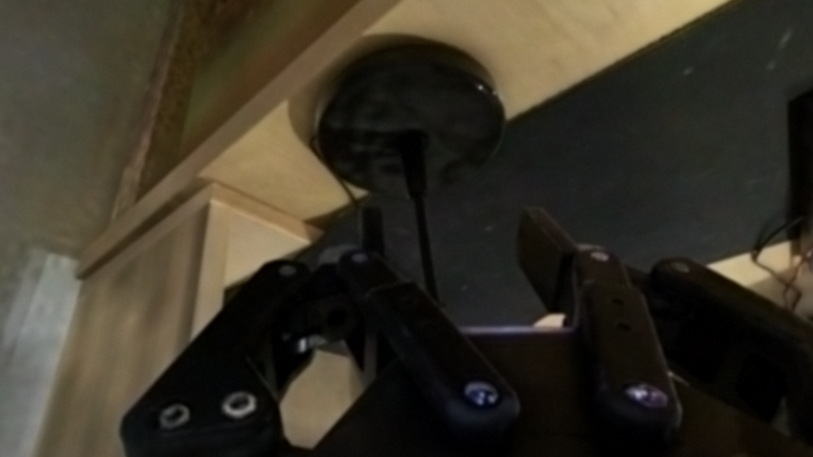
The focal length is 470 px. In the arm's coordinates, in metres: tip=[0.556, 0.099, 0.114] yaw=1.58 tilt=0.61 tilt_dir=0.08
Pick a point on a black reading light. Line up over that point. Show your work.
Black reading light: pixel (450, 109)
Where the gripper would land: (408, 9)
Offset right in the image ≈ 0.027 m
Offset up in the image ≈ -0.051 m
Image right, in the arm's axes = (cos(yaw), sin(yaw)) = (cos(1.58), sin(1.58)) = (-0.009, 1.000)
Image up, in the arm's axes = (-sin(yaw), cos(yaw)) = (-1.000, -0.009)
Move = offset right × image right + offset up × image up = 0.027 × (-0.009, 1.000) + (-0.051) × (-1.000, -0.009) = (0.051, 0.027) m
Goal = tip + move = (0.556, 0.099) + (0.051, 0.027) = (0.607, 0.126) m
Distance to move = √(0.051² + 0.027²) = 0.058 m
Already lined up (within 0.02 m)? 0.058 ≥ 0.02, so no
